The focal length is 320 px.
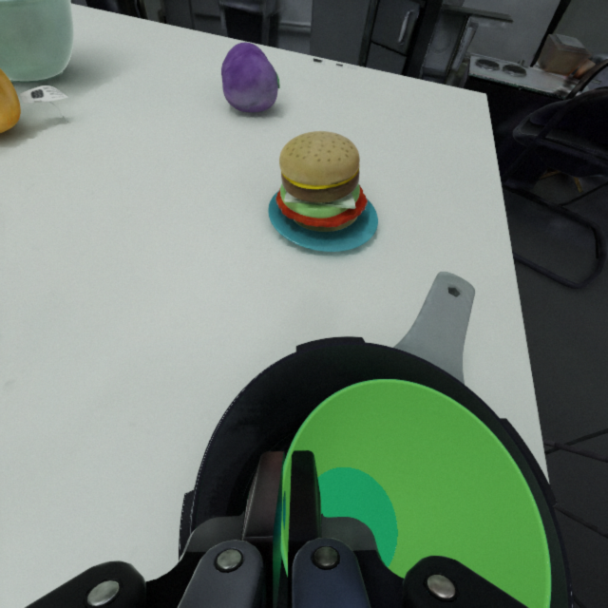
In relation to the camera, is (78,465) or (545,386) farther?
(545,386)

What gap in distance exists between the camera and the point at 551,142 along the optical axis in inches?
46.33

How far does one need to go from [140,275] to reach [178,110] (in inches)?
10.96

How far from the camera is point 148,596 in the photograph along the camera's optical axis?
54mm

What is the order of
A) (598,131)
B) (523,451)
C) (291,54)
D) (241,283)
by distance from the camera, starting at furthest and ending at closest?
(598,131)
(291,54)
(241,283)
(523,451)

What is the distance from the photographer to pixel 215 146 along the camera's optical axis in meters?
0.369

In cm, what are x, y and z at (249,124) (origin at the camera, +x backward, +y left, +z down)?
(-40.8, 6.9, -22.5)

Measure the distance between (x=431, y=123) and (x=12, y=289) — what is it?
20.37 inches

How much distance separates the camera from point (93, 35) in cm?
53.8

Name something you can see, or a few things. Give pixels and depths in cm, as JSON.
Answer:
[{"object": "toy food", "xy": [335, 195], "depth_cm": 26.0}, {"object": "toy hamburger", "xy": [326, 156], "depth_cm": 24.7}, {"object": "black chair", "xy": [560, 146], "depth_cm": 116.6}]

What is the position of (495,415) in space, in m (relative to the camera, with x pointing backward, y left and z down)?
(-0.123, -0.072, 0.042)

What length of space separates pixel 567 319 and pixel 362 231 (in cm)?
144.2

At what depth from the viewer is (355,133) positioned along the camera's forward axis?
1.384ft

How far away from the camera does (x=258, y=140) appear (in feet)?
1.272

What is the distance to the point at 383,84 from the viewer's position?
1.756ft

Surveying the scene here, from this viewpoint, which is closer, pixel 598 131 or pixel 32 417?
pixel 32 417

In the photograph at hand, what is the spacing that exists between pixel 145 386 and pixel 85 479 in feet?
0.175

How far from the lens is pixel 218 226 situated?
29.0 cm
